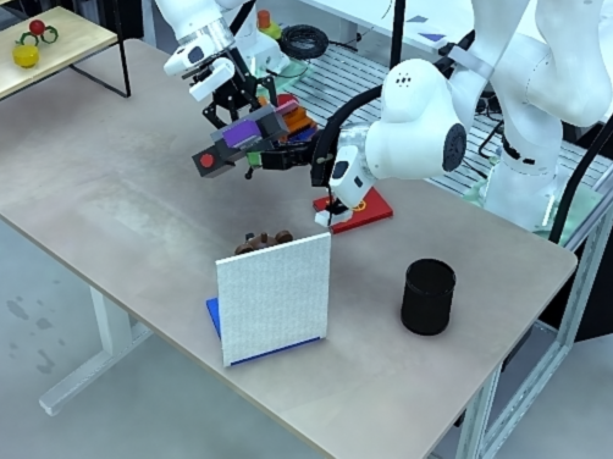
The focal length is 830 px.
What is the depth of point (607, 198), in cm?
181.6
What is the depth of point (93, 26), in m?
1.769
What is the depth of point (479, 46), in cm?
130.0
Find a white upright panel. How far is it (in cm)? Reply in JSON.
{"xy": [275, 319], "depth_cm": 124.9}
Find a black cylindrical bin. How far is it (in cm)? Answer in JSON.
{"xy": [431, 311], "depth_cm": 129.5}
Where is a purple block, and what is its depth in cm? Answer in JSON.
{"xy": [247, 128], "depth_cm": 126.8}
